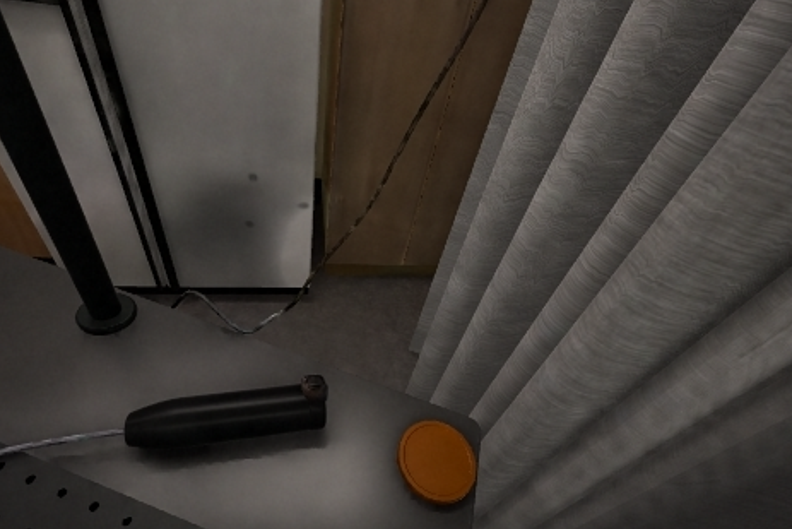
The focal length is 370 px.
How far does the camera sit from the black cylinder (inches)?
About 11.4 inches

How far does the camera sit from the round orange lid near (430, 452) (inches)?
About 12.7 inches

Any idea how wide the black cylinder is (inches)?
About 1.5 inches

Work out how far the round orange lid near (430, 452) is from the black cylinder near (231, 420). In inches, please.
About 6.6 inches

